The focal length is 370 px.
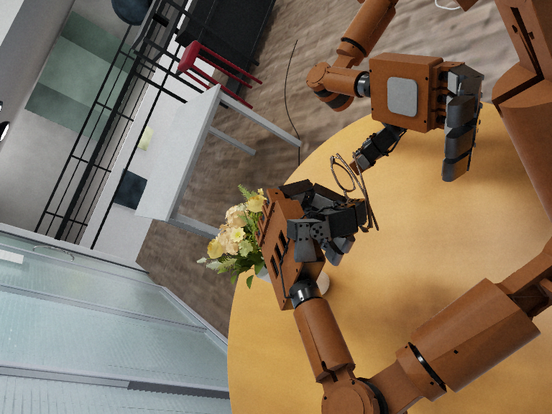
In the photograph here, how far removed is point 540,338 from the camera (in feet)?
1.774

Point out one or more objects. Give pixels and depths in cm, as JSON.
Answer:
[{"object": "flower bouquet", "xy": [217, 245], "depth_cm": 77.9}, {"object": "glasses", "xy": [345, 179], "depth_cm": 63.3}]

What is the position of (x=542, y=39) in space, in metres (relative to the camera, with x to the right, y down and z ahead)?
(0.152, -0.096, 0.210)

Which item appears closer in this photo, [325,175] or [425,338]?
[425,338]

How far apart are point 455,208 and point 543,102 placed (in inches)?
21.24

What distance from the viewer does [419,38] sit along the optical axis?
2.110 meters

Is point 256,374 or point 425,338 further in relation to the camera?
point 256,374

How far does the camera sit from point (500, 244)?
63.2cm

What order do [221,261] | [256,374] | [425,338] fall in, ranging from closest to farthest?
[425,338] < [221,261] < [256,374]

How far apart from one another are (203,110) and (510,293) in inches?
86.67

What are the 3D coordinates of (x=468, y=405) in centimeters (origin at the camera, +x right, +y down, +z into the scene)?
(30.5, 31.3, 58.1)

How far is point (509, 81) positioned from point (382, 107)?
1.400 feet

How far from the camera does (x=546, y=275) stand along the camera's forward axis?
14.64 inches

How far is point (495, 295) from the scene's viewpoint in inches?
14.80

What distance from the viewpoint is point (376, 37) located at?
797 mm

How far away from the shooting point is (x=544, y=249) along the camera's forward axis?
0.381 m

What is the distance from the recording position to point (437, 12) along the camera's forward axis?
81.56 inches

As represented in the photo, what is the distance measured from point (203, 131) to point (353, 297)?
1700 mm
